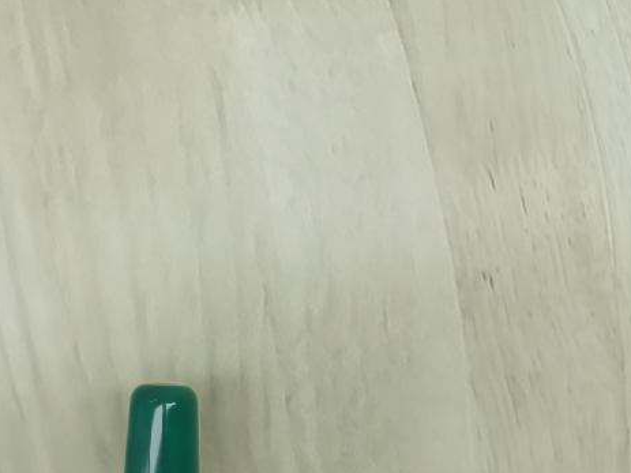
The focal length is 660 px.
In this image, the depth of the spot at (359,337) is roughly 171 mm.
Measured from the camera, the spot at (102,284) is 161 mm away.
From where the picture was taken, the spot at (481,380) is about 176 mm away.
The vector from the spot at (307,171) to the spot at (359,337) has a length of 45 mm.
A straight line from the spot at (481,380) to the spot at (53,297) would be 117 mm long.
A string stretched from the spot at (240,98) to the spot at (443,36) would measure 60 mm.
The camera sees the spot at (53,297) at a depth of 159 mm.
